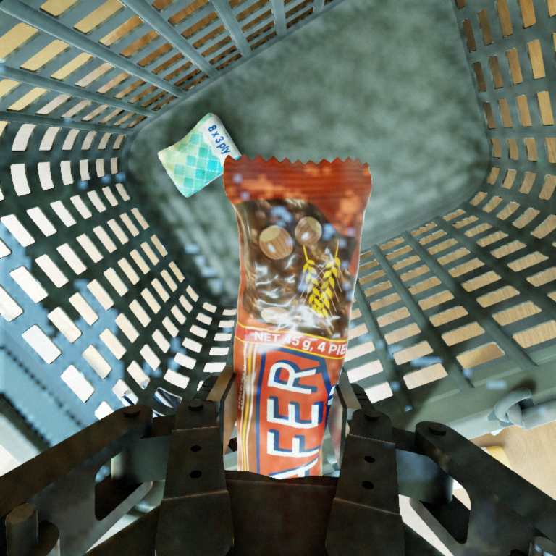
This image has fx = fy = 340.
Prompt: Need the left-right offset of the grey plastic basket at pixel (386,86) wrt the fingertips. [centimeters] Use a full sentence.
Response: Taken left-right from the claw, the grey plastic basket at pixel (386,86) is located 9.9 cm to the right.

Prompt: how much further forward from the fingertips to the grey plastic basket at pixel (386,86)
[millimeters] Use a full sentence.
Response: Moving straight along its axis, the tool tip reaches the level of the grey plastic basket at pixel (386,86) after 214 mm.

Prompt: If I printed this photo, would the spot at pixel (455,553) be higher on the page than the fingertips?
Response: No.

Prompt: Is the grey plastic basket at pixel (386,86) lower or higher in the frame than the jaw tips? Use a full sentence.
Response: The grey plastic basket at pixel (386,86) is higher in the frame.

